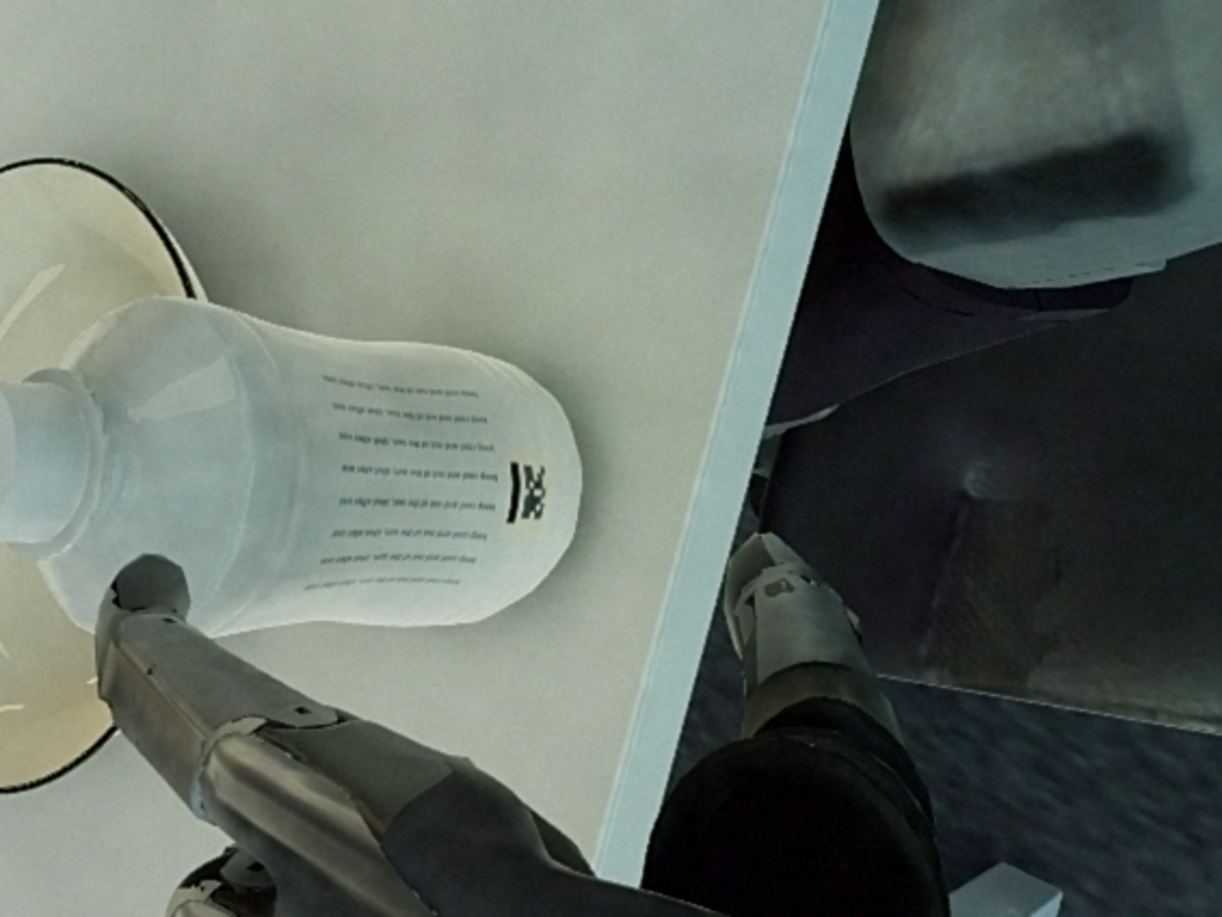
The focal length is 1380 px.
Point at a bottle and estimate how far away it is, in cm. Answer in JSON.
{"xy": [316, 442], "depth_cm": 24.8}
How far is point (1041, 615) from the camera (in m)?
0.485
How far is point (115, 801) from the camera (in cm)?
40.3
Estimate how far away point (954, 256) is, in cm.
36.2
